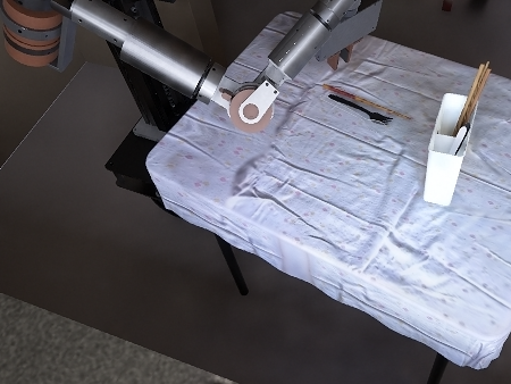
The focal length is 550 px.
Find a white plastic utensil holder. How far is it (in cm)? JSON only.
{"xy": [438, 192], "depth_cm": 109.0}
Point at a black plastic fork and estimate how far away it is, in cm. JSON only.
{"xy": [382, 117], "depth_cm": 126.2}
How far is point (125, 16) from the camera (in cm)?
83.1
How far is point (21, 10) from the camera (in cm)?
81.7
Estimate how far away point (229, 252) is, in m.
1.635
